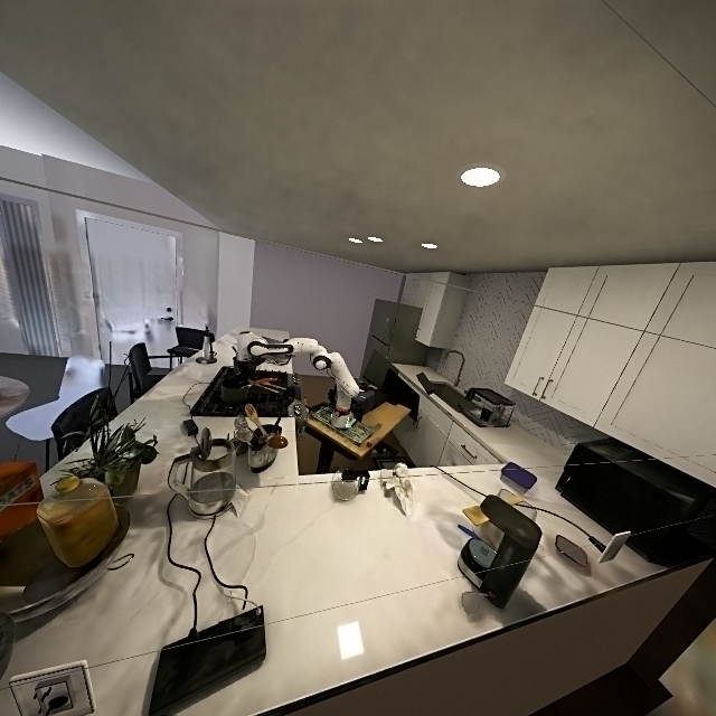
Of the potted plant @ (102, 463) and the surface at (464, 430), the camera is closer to the potted plant @ (102, 463).
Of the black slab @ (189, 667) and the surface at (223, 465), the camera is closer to the black slab @ (189, 667).
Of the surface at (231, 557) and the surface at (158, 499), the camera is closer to the surface at (231, 557).
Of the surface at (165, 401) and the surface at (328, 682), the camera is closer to the surface at (328, 682).
